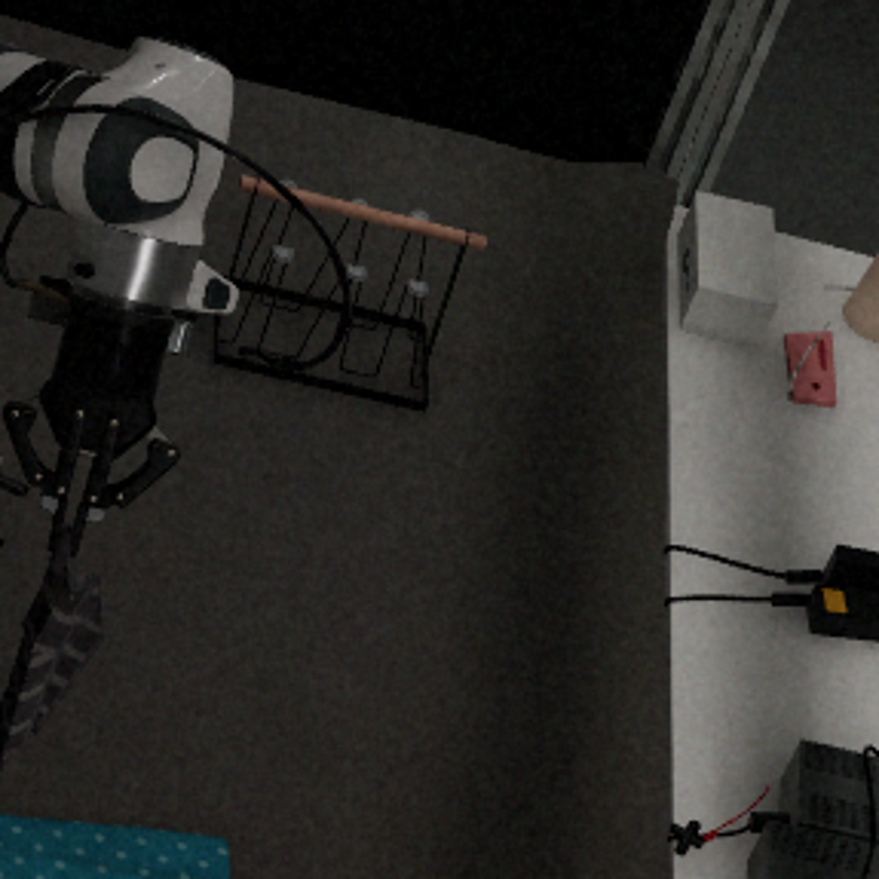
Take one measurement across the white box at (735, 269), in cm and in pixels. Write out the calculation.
Physical size ≈ 10.7 cm
Endpoints: (677, 269), (774, 269)
Apparent size = 774 - 677 = 97 px
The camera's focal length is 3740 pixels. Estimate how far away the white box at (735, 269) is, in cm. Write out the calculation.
Depth = focal length * physical size / apparent size = 3740 * 10.7 / 97 = 412.6 cm
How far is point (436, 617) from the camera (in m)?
3.561
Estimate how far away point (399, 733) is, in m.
3.434
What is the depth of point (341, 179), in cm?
400.9
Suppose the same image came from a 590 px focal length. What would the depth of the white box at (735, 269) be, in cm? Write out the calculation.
Depth = focal length * physical size / apparent size = 590 * 10.7 / 97 = 65.1 cm
